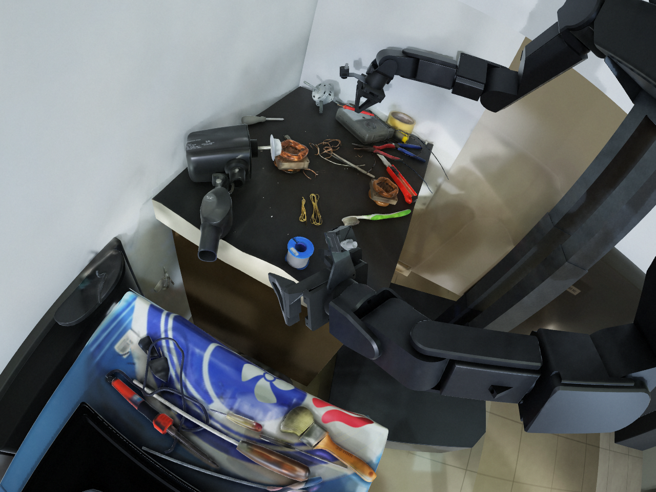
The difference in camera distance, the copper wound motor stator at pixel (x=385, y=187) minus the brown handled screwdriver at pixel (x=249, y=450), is 0.40 m.
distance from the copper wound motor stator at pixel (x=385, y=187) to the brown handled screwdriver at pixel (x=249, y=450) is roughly 0.66 m
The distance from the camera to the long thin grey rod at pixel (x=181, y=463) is 0.37 m.
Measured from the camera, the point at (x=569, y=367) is 0.25 m away.
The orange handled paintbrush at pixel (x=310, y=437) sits 0.44 m from the camera.
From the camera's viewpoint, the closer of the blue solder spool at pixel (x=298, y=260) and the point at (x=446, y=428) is the blue solder spool at pixel (x=298, y=260).
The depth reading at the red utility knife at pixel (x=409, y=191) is 0.83 m.
